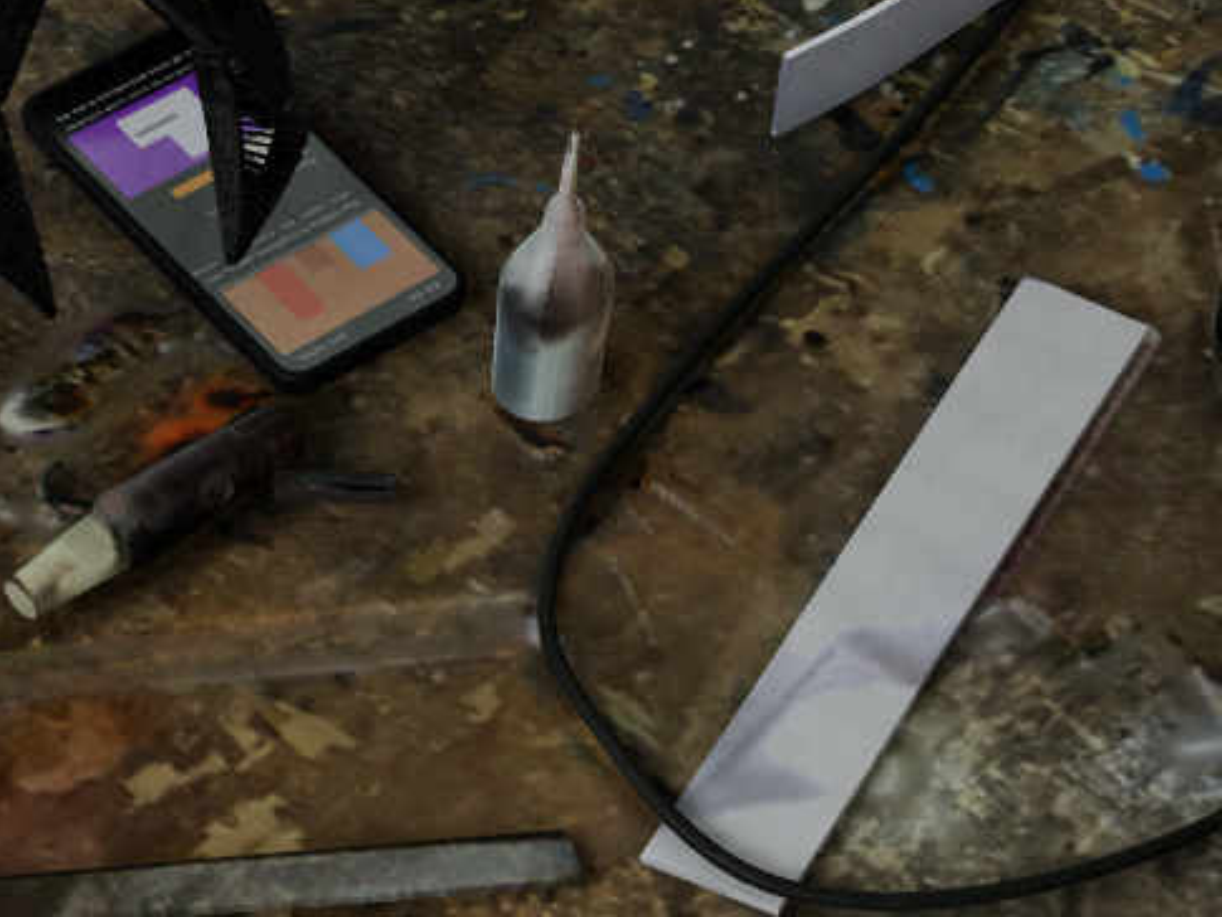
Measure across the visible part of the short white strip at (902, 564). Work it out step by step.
Real size ≈ 4.9 cm
Edges: (854, 533), (969, 609)
Size in the image = √((969 − 854)² + (609 − 533)²) = 138 px
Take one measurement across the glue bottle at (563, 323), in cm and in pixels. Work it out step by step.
Real size ≈ 3.8 cm
Edges: (496, 317), (607, 328)
Size in the image = √((607 − 496)² + (328 − 317)²) = 112 px
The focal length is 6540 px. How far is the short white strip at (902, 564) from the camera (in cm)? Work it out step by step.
Depth = focal length × real size / size in the image = 6540 × 4.9 / 138 = 232.2 cm
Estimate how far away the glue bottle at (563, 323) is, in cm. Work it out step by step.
Depth = focal length × real size / size in the image = 6540 × 3.8 / 112 = 221.9 cm
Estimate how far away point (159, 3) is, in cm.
220.1
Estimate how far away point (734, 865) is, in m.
2.115
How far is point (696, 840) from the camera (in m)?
2.122
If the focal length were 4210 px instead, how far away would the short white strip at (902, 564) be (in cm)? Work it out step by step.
Depth = focal length × real size / size in the image = 4210 × 4.9 / 138 = 149.5 cm
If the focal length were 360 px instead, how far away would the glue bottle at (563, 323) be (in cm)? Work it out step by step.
Depth = focal length × real size / size in the image = 360 × 3.8 / 112 = 12.2 cm
